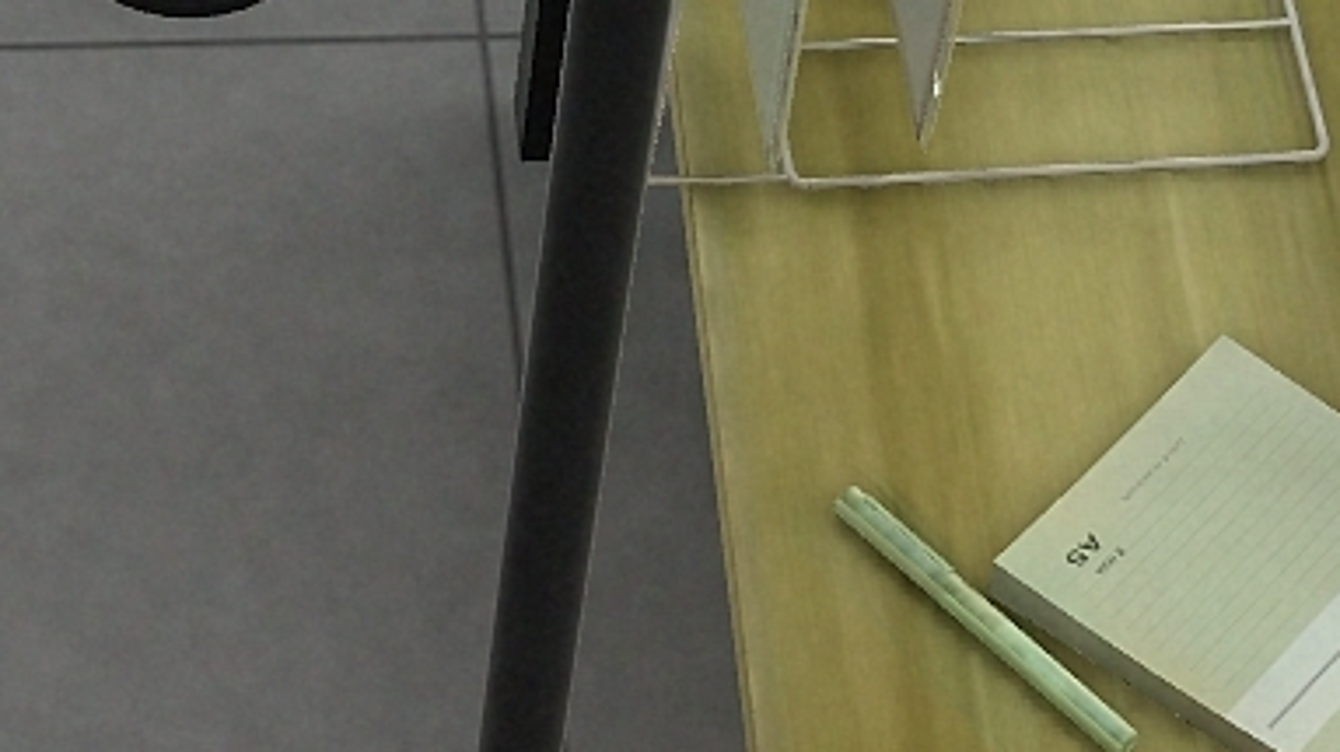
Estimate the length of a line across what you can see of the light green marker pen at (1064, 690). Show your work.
Physical span: about 8.7 cm
Edges: (948, 589), (1130, 748)
Span in pixels = sqrt((1130 - 948)^2 + (748 - 589)^2) = 242 px
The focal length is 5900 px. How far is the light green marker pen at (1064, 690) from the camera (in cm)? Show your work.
Distance from the camera = focal length * physical span / span in pixels = 5900 * 8.7 / 242 = 212.1 cm
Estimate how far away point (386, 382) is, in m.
3.07
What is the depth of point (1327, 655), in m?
2.08
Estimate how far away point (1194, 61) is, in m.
2.28
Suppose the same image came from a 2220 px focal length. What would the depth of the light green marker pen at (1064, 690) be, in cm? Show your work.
Distance from the camera = focal length * physical span / span in pixels = 2220 * 8.7 / 242 = 79.8 cm
